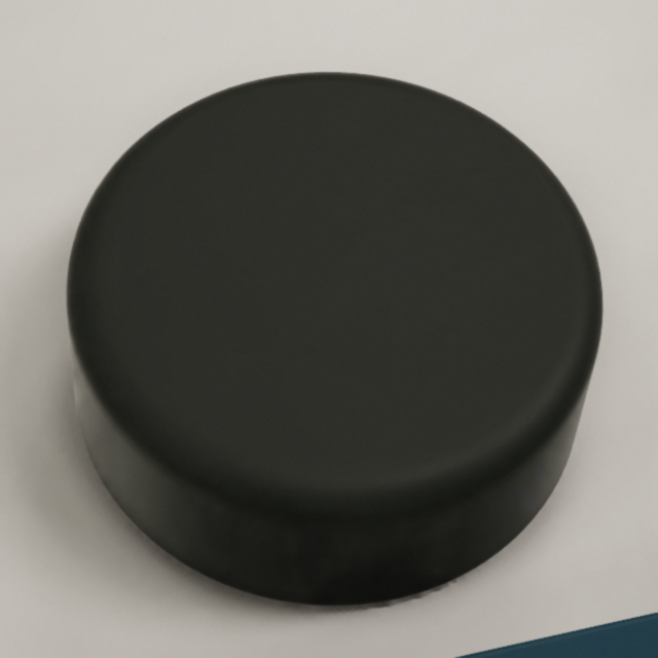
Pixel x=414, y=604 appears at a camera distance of 520 millimeters.
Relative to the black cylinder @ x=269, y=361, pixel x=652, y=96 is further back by 113 millimeters.
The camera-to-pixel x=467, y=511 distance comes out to 493 millimeters.
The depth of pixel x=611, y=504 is 537 millimeters.
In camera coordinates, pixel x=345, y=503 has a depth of 479 millimeters.
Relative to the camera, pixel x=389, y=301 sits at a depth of 505 millimeters.
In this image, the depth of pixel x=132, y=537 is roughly 526 millimeters.
